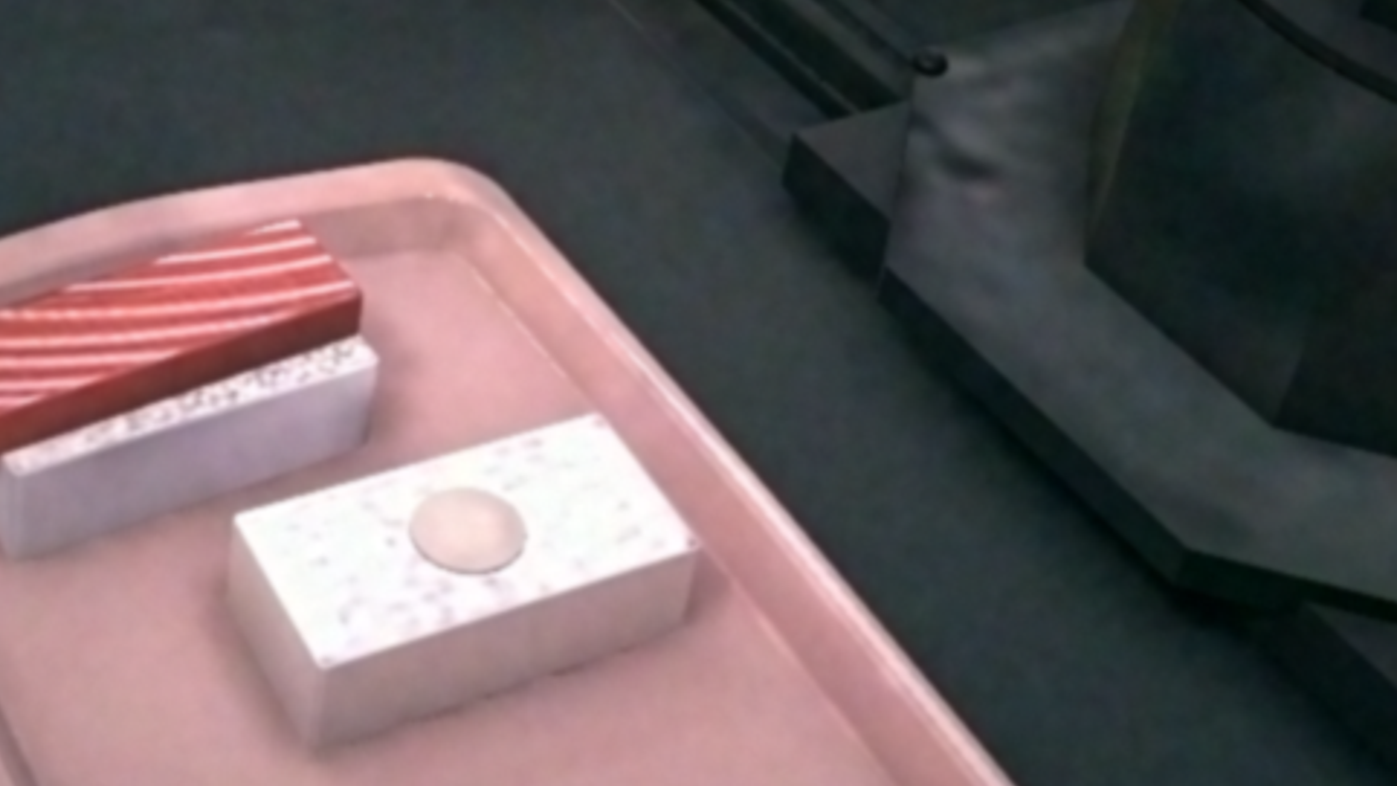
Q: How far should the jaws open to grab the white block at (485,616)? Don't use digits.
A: four centimetres
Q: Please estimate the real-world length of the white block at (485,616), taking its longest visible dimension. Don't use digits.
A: seven centimetres
